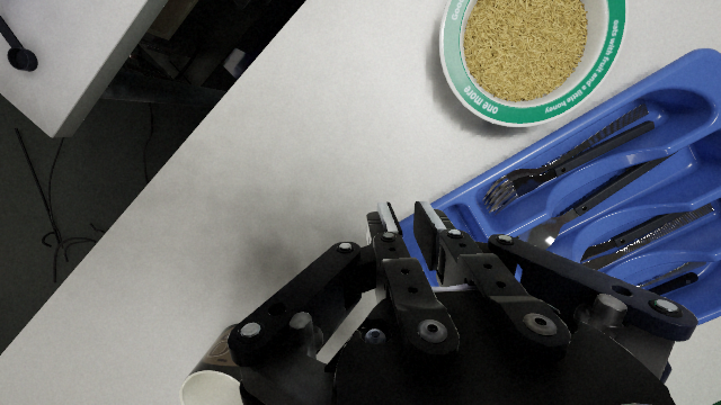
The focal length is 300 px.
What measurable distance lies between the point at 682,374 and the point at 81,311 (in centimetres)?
86.0

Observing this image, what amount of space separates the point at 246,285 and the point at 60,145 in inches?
50.42

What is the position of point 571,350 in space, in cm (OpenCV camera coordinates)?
(5.1, 3.6, 7.2)

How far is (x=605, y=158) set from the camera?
33.3 cm

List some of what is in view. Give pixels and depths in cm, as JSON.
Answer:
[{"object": "white bowl", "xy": [614, 27], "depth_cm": 27.2}, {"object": "black-handled utensil", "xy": [684, 281], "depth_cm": 36.6}, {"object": "grains", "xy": [480, 56], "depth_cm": 29.5}, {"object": "knife", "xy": [637, 244], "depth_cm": 36.2}, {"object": "ribbed fork", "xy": [617, 123], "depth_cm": 33.0}]

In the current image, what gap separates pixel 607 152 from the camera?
0.337 metres

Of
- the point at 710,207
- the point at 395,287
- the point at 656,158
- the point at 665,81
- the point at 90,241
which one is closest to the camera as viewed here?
the point at 395,287

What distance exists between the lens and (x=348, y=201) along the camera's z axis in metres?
0.380

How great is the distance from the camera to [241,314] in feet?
1.425

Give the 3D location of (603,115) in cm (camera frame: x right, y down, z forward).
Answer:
(23.4, -8.4, 29.1)

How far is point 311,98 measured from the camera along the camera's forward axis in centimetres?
35.1

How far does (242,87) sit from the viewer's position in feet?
1.158

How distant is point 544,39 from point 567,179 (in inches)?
6.03

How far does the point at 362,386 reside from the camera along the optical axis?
0.211 ft

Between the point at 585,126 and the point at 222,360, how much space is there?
477 millimetres

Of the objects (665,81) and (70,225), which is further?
(70,225)

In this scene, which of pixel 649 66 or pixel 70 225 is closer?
pixel 649 66

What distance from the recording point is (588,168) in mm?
341
